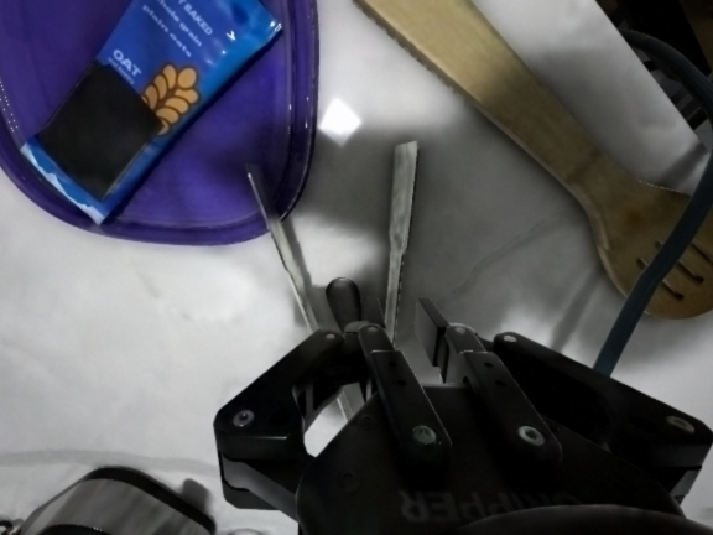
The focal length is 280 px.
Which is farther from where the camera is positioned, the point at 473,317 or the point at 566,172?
the point at 473,317

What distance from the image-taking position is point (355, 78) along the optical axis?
140 mm

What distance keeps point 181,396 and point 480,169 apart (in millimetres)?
266

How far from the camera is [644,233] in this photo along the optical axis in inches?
6.76

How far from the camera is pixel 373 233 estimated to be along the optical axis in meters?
0.171

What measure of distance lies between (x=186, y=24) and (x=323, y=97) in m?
0.064

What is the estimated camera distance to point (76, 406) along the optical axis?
21.4 cm

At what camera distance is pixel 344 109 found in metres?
0.145

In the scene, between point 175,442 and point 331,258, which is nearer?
point 331,258

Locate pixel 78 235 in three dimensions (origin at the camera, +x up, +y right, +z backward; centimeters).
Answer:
(1.9, -17.2, -16.3)

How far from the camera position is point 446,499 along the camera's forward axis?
0.060 m

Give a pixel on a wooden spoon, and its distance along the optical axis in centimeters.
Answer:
[457, 45], 13.0 centimeters

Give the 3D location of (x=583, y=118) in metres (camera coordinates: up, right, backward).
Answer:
(0.077, 0.117, -0.153)

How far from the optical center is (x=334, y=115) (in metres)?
0.146

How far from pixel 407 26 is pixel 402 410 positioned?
6.04 inches

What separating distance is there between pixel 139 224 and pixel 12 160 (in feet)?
0.212

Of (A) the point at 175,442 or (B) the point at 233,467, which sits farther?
(A) the point at 175,442

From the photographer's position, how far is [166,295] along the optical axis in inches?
7.10
